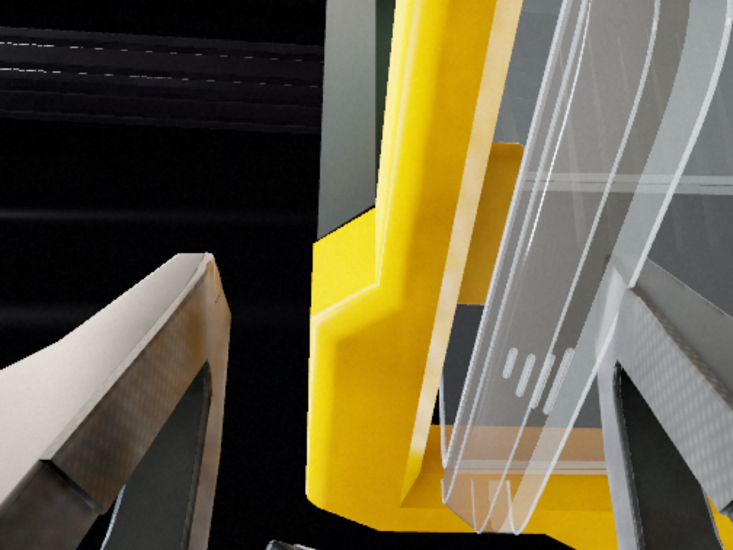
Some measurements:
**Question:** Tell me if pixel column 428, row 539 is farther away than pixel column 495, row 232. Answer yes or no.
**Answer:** Yes

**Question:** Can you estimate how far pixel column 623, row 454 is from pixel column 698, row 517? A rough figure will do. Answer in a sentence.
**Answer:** Pixel column 698, row 517 and pixel column 623, row 454 are 1 cm apart.

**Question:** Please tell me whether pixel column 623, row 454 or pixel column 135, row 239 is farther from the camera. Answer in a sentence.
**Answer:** Between pixel column 135, row 239 and pixel column 623, row 454, the one that lies farther from the camera is pixel column 135, row 239.

